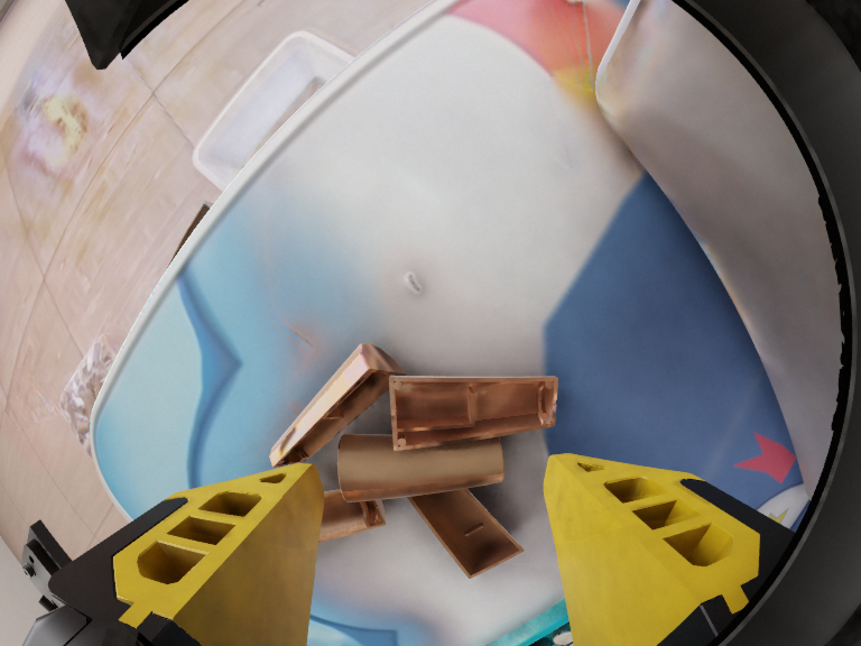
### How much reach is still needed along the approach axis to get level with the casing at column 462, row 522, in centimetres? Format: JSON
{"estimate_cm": 1.1}

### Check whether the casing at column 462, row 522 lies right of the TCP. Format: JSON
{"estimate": true}

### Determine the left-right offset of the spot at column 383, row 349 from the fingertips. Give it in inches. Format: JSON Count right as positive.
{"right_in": -0.6}

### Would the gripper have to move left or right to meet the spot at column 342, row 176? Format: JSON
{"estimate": "left"}

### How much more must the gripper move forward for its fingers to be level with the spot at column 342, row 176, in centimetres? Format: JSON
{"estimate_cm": 4.6}

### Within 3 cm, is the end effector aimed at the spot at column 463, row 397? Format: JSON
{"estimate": true}

